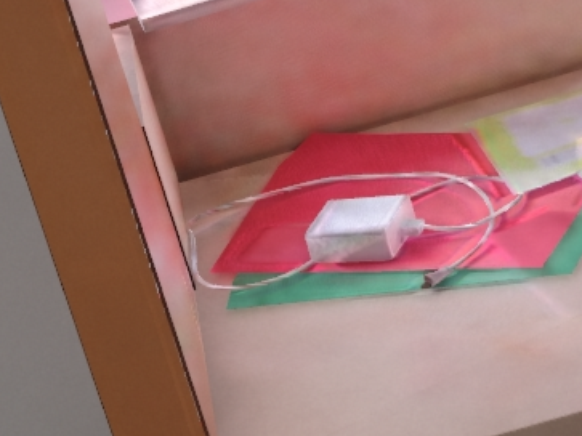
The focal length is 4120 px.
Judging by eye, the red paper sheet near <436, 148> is 11.4 feet from the camera.
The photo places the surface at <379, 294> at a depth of 10.9 feet.
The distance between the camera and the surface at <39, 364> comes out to 10.1 feet.
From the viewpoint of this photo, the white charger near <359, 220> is 11.0 feet away.
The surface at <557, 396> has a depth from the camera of 10.2 feet.
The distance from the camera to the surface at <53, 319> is 10.0 feet.
